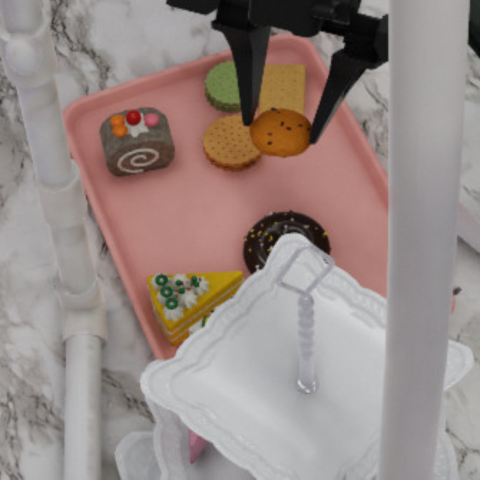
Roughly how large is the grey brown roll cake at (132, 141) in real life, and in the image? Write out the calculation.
Real size: about 5.4 cm
Endpoints: (103, 148), (170, 133)
Size in the image = sqrt((170 - 103)^2 + (148 - 133)^2) = 69 px
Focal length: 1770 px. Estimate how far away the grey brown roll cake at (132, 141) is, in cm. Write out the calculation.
Distance = focal length * real size / size in the image = 1770 * 5.4 / 69 = 138.5 cm
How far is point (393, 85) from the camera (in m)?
0.584
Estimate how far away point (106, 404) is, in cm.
129.9
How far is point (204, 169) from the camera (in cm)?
142.3
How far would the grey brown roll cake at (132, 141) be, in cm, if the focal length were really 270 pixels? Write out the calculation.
Distance = focal length * real size / size in the image = 270 * 5.4 / 69 = 21.1 cm
